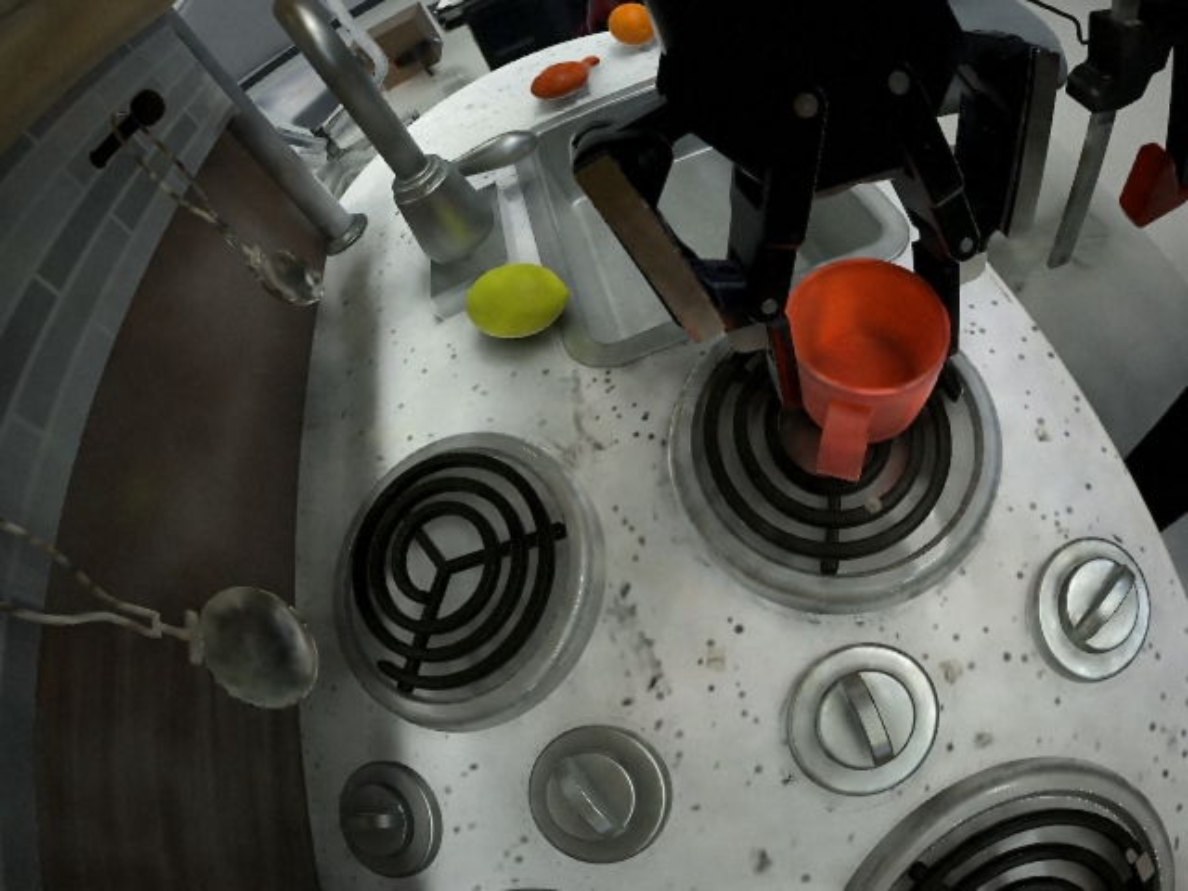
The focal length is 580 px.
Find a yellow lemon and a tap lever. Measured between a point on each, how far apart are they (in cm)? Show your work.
Yellow lemon: pixel (541, 301), depth: about 26.5 cm
Tap lever: pixel (502, 147), depth: about 32.0 cm
Gap across the image: about 11.9 cm
Depth gap = 32.0 - 26.5 = 5.5 cm
Straight-line distance = sqrt(gap across the image^2 + depth gap^2) = sqrt(11.9^2 + 5.5^2) = 13.1 cm
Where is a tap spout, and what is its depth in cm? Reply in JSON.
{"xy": [312, 25], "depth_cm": 19.7}
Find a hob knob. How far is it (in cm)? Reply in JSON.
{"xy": [383, 836], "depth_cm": 18.5}
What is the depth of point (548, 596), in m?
0.21
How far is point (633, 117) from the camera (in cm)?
12.4
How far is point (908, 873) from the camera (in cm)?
12.6
